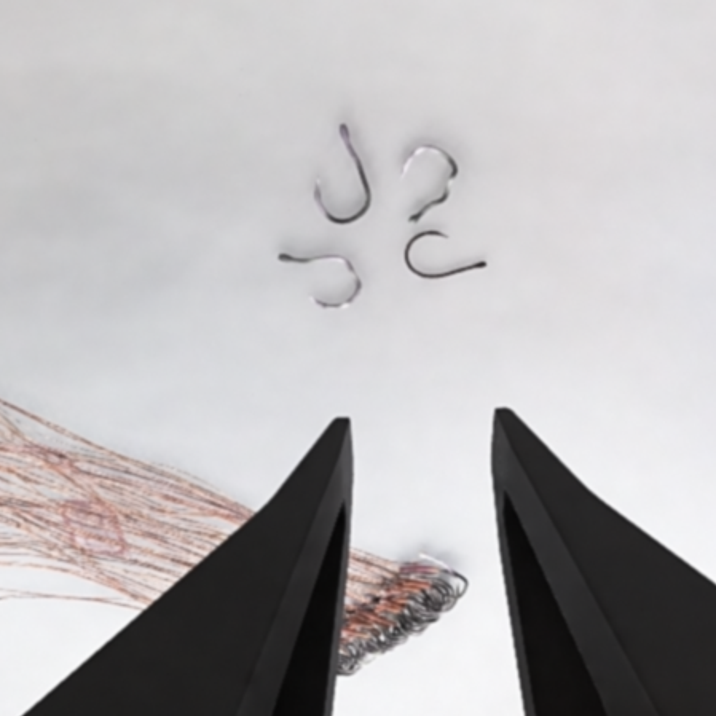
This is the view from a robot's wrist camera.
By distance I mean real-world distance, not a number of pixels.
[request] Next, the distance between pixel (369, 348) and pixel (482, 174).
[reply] 8.1 centimeters
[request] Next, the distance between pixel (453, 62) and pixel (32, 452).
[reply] 24.1 centimeters
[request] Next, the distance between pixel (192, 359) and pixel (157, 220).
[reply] 6.0 centimeters
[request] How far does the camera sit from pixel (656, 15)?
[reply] 15.3 centimeters
